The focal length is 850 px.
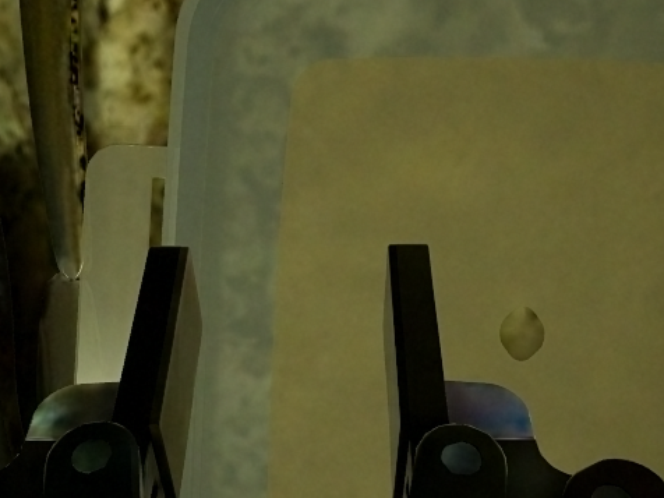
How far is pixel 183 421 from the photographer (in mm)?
136

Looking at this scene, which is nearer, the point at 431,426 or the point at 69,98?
the point at 431,426

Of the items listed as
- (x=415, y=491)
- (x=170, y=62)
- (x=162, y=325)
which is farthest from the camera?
(x=170, y=62)

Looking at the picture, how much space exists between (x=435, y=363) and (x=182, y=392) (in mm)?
41

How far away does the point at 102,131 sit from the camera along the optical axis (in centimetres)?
22.0

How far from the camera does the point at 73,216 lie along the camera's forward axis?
8.49 inches

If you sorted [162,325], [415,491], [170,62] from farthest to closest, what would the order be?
[170,62]
[162,325]
[415,491]

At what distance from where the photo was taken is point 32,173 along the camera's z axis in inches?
8.89

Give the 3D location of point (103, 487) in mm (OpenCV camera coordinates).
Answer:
(-28, 30, 106)

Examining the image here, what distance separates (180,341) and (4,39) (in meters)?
0.13

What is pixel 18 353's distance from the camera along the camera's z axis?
0.23 metres

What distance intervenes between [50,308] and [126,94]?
5.9 centimetres

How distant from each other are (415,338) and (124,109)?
12.1cm

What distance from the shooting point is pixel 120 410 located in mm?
118

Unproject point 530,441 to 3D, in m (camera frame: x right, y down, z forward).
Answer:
(0.028, 0.027, 0.119)

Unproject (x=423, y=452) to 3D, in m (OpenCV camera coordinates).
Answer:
(0.012, 0.026, 0.110)

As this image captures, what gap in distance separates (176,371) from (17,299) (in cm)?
11.7

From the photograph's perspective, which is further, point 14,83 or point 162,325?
point 14,83

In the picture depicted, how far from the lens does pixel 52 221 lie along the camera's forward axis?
21.8 centimetres

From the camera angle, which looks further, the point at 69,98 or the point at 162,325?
the point at 69,98

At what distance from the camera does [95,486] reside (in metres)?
0.11

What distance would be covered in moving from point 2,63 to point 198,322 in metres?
0.12

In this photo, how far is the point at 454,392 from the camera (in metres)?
0.12
